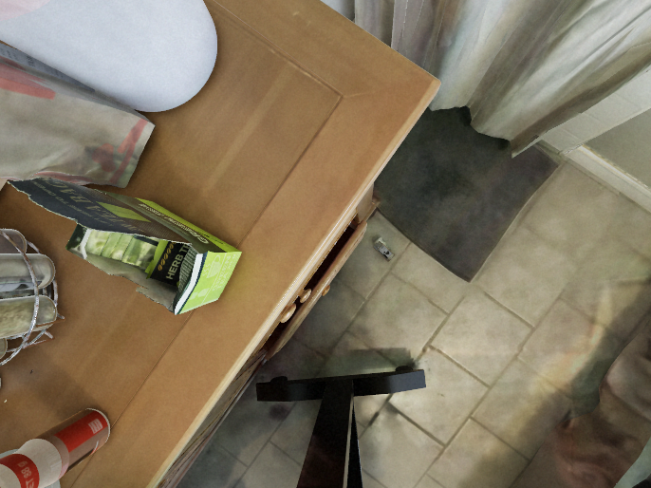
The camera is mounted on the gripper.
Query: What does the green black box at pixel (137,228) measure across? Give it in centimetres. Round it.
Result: 9 cm
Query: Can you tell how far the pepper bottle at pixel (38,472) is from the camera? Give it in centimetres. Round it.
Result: 29 cm
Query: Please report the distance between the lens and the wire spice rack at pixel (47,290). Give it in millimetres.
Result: 373 mm
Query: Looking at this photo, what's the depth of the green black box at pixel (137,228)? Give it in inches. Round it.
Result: 9 in
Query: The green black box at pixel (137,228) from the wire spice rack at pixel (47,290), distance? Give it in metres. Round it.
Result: 0.27 m
